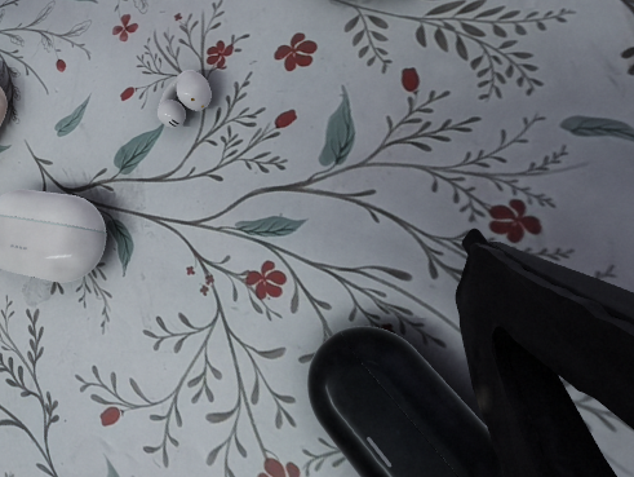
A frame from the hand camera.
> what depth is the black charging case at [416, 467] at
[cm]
14.9
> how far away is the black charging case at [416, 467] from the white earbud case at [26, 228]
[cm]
17.5
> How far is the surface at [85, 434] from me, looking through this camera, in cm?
19.7
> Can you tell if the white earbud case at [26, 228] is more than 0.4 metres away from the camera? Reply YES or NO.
NO
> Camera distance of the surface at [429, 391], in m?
0.153
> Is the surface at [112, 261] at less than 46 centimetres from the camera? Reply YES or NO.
YES
